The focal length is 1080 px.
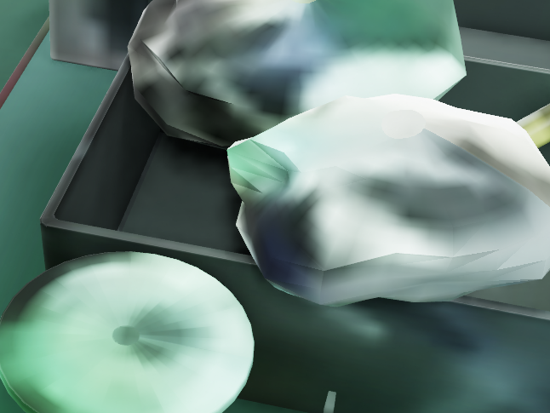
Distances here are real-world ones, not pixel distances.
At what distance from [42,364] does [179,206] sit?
6.49 inches

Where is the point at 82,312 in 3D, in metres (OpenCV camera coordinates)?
(-0.054, 0.030, 0.302)

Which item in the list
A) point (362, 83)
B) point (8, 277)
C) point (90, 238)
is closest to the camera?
point (90, 238)

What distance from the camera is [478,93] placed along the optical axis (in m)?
0.447

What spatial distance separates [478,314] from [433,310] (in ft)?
0.043

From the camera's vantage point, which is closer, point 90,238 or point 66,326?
point 66,326

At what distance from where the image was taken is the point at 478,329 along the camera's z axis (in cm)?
32.9

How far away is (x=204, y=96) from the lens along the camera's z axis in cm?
37.8

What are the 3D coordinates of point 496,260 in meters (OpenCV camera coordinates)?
(0.058, 0.014, 0.287)

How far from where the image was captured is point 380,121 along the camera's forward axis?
1.021ft

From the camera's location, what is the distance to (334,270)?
10.90 inches

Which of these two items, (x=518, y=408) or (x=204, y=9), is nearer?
(x=518, y=408)

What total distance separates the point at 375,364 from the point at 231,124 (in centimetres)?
9.6

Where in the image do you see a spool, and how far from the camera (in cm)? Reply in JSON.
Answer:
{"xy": [124, 398], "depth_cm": 28.0}

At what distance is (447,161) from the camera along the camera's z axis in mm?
302

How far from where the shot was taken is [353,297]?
0.290 metres

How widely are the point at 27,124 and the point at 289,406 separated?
0.642ft

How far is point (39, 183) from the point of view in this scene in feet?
1.481
